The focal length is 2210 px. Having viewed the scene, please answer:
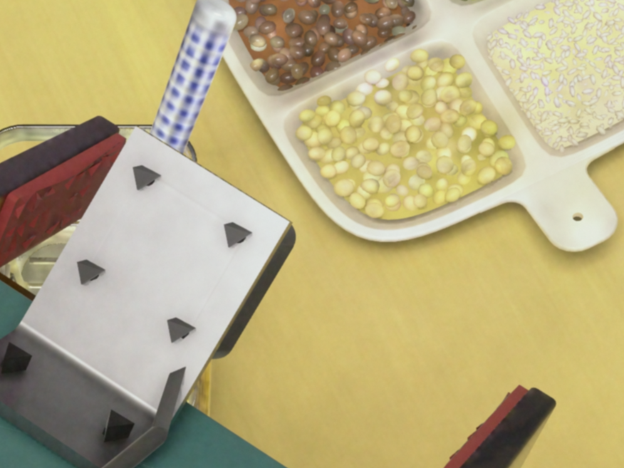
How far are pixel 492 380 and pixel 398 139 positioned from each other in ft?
0.316

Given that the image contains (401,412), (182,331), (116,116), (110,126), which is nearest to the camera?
(182,331)

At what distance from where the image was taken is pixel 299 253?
822 millimetres

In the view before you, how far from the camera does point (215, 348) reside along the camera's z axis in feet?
1.039

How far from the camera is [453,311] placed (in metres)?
0.811

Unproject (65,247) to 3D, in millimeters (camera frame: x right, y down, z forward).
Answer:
(-36, 2, 322)

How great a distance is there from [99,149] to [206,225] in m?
0.097

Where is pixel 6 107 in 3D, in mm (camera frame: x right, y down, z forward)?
(-118, -49, 850)

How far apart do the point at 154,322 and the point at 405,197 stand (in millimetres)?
497

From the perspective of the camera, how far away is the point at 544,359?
802 mm

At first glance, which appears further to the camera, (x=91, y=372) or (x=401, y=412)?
(x=401, y=412)

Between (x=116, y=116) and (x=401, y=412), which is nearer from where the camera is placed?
(x=401, y=412)

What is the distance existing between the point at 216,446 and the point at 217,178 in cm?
4.0

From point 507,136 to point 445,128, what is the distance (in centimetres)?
2.4

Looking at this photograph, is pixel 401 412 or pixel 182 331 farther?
pixel 401 412

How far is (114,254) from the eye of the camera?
32.0cm

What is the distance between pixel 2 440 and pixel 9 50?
0.570 m

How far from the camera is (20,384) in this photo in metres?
0.312

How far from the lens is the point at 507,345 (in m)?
0.805

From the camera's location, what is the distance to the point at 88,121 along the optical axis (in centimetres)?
41.6

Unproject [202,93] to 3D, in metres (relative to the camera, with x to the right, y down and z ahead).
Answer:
(-0.035, -0.045, 0.707)

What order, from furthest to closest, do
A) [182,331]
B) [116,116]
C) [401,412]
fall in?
[116,116]
[401,412]
[182,331]

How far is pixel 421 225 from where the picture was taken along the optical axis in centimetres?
80.1
